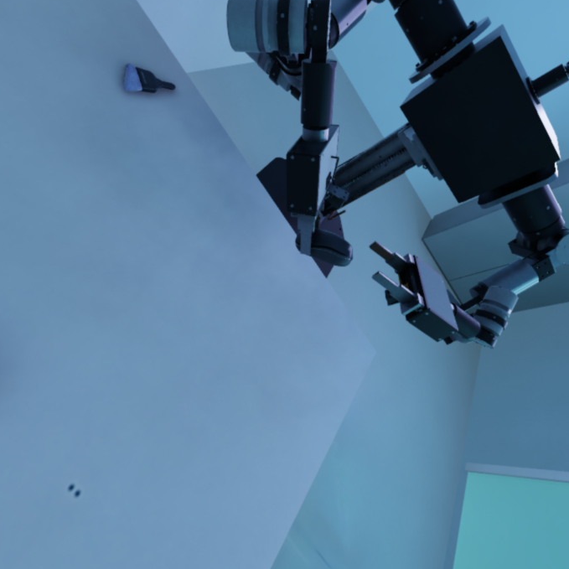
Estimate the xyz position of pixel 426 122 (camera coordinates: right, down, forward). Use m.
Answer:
(0.379, -0.431, 0.912)

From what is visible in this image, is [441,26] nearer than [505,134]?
Yes

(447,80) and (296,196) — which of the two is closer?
(296,196)

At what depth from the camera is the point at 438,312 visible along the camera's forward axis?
0.59 metres

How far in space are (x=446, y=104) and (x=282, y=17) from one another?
2.155ft

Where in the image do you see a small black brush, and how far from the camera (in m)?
(134, 75), 0.630 m

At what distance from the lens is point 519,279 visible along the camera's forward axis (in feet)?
3.17

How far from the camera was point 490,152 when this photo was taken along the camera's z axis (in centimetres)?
89.2

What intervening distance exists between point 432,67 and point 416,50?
0.280 ft

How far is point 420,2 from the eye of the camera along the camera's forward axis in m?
0.78

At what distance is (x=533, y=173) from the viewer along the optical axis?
0.92 m

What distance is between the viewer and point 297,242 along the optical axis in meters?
0.58

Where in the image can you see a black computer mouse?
(328, 241)

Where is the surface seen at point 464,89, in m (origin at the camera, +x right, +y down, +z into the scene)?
(0.437, -0.474, 0.828)

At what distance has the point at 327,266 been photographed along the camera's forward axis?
5.094 feet

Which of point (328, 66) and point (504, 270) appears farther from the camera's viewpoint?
point (504, 270)

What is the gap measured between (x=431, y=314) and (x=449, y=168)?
579mm

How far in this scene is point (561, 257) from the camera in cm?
98.4

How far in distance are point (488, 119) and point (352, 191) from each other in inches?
25.73
